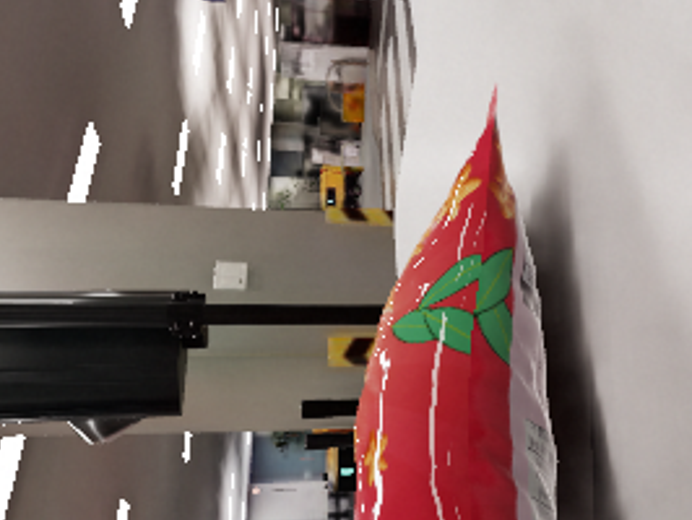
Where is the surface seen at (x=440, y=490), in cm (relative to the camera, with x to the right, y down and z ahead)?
(2.5, 5.6, 14.1)

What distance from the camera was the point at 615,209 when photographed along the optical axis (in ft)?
0.54

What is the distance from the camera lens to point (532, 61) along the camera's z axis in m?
0.24

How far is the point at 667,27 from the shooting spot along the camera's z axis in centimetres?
14.4

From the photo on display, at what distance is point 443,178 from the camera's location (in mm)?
420

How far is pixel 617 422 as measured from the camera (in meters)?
0.16

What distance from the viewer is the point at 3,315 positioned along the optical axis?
1.53m

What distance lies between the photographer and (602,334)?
0.17m

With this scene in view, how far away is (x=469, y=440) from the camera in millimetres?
146

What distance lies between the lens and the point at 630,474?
149 millimetres
